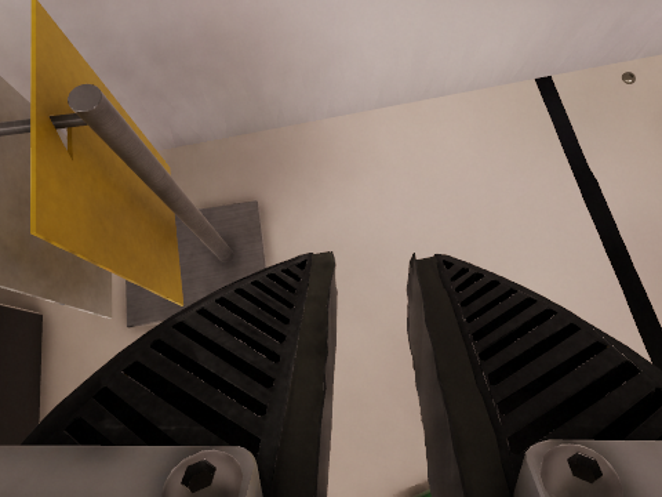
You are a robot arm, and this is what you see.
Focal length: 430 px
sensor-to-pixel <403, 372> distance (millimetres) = 335
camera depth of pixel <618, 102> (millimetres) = 404
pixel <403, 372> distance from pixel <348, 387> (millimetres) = 45
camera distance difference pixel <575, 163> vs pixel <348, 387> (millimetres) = 52
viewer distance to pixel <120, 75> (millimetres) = 306
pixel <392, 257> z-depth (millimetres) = 363
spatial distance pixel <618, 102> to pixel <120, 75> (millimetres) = 437
